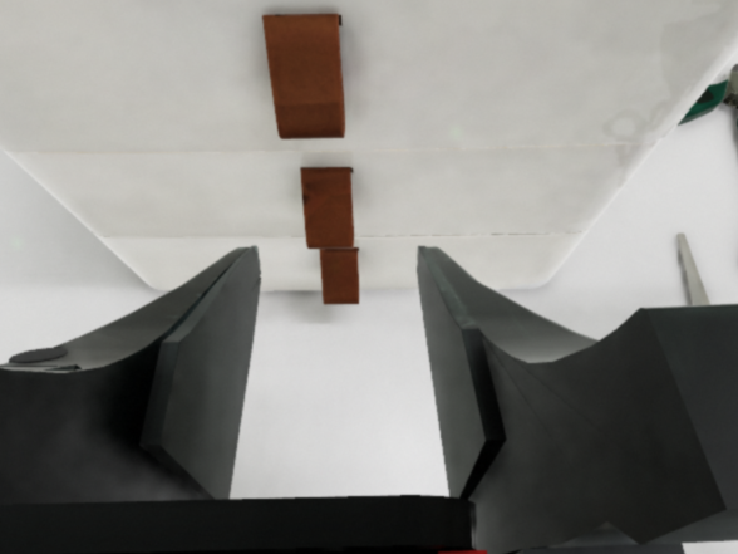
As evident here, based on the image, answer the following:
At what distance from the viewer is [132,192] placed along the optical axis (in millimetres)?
238

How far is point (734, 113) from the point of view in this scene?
39.9 centimetres

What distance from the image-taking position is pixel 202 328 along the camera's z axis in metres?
0.10

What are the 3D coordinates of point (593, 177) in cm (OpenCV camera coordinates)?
(9.3, -4.1, 22.8)

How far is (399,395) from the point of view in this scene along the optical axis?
0.33m

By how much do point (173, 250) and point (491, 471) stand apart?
9.67 inches

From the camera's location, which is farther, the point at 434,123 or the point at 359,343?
the point at 359,343

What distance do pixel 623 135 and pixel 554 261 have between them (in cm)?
12.2

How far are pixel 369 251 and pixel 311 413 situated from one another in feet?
0.34

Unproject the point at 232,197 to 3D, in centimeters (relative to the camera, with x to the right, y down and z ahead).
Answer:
(-6.0, -3.5, 24.1)

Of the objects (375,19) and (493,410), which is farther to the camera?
(375,19)

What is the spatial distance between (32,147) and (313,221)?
0.357ft

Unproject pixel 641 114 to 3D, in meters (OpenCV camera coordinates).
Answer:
(0.093, -0.055, 0.188)

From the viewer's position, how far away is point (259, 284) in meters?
0.15

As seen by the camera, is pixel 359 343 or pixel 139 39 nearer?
pixel 139 39

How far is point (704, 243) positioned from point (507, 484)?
0.35 m

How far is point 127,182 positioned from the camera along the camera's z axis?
9.06 inches

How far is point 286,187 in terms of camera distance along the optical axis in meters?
0.23

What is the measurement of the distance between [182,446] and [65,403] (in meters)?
0.03

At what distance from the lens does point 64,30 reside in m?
0.15

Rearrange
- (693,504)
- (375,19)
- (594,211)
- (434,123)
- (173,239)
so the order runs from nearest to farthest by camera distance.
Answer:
1. (693,504)
2. (375,19)
3. (434,123)
4. (594,211)
5. (173,239)

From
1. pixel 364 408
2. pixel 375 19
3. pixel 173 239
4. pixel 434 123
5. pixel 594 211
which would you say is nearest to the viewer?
pixel 375 19

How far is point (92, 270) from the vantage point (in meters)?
0.36
